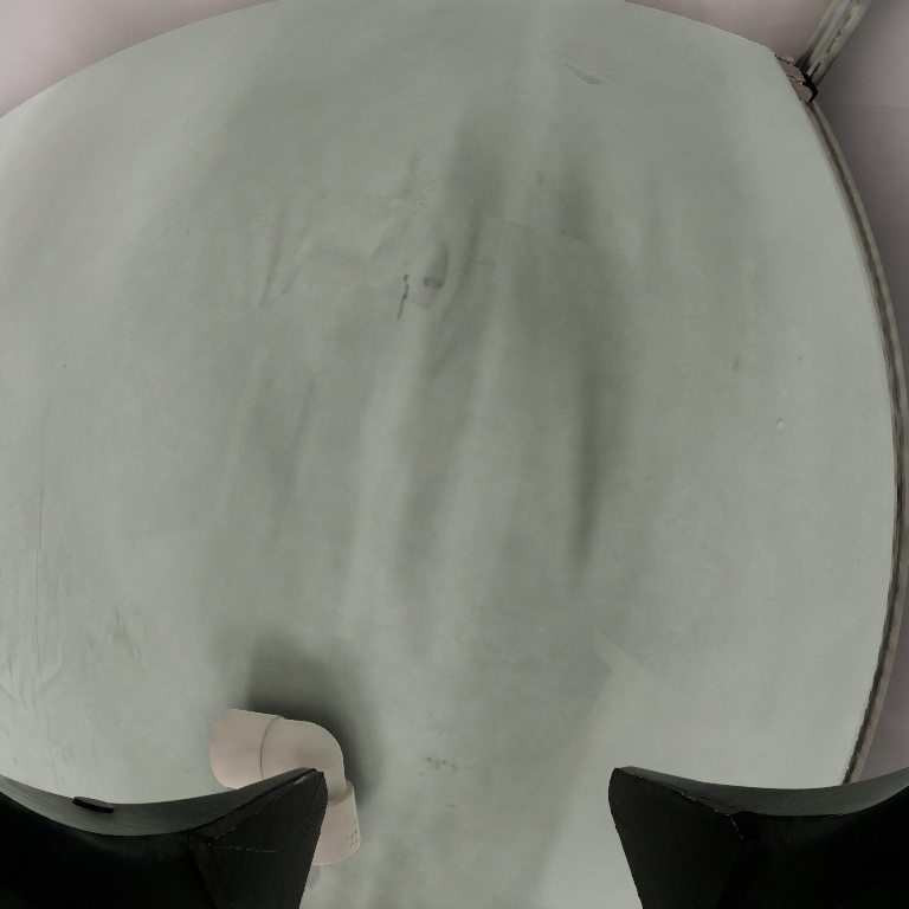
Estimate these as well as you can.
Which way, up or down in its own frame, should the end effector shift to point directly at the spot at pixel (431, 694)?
down
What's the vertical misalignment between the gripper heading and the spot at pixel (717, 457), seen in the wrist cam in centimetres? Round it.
6 up
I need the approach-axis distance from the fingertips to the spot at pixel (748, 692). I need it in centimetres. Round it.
4
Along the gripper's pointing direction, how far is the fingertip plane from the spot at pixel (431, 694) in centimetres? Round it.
5
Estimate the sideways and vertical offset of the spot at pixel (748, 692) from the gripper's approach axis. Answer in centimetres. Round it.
12 right, 3 down
